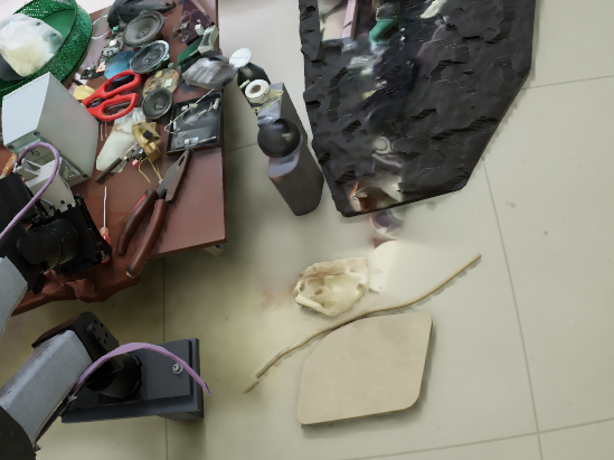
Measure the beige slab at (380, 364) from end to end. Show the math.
Real span: about 19.7 cm
Opposite edges: (300, 377), (427, 358)
Span in the image = sqrt((427 - 300)^2 + (377 - 358)^2) = 128 px
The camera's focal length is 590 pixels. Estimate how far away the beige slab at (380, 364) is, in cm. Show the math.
Depth = focal length * real span / span in the image = 590 * 19.7 / 128 = 90.8 cm
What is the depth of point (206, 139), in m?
0.881
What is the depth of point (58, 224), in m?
0.723
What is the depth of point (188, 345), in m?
0.766
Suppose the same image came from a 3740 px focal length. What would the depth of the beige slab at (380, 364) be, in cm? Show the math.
Depth = focal length * real span / span in the image = 3740 * 19.7 / 128 = 575.6 cm
